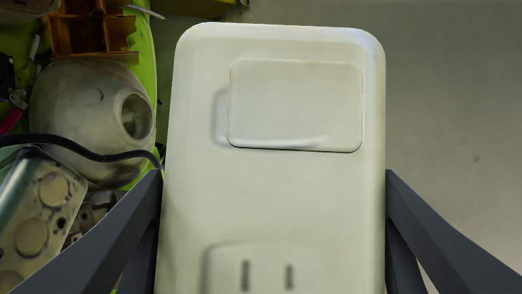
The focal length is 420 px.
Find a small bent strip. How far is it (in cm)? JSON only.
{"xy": [22, 92], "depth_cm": 28.5}
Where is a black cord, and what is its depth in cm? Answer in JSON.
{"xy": [138, 153], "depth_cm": 31.2}
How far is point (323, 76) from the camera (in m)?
0.122
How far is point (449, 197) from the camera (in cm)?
39.2
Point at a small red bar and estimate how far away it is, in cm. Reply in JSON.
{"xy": [7, 122], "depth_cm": 27.1}
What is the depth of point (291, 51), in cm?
12.4
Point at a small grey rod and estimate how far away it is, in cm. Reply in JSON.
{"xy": [34, 45], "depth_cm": 29.7}
